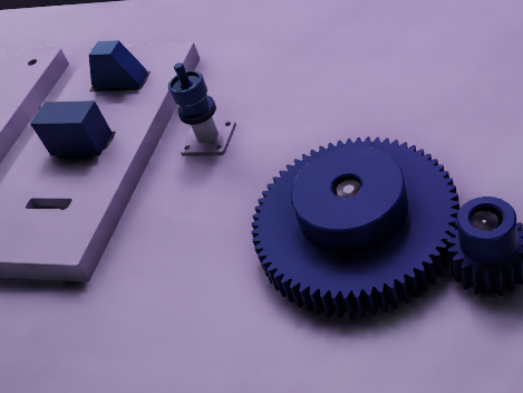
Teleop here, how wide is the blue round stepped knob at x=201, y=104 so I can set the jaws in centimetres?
Somewhere near 1.2 cm.
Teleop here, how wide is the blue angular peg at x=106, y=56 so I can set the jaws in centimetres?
I'd say 2.0 cm.
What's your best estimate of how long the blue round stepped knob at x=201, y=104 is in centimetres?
Roughly 2.3 cm at its longest.
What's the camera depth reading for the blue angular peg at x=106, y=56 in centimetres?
Looks like 27.4 cm.
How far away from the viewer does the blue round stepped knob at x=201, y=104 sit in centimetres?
24.8 cm, roughly.
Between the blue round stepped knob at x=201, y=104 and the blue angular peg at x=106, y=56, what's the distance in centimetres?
roughly 5.3 cm
